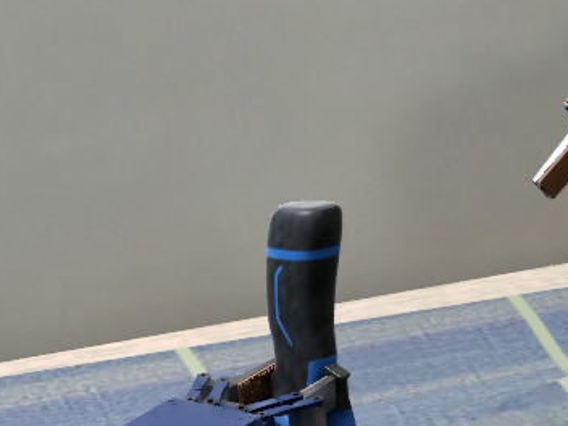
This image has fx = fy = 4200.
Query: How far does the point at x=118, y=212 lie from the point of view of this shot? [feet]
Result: 12.4 feet
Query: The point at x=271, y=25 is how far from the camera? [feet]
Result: 12.2 feet
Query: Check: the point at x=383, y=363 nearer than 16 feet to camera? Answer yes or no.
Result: yes
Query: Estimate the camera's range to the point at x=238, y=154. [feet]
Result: 12.4 feet
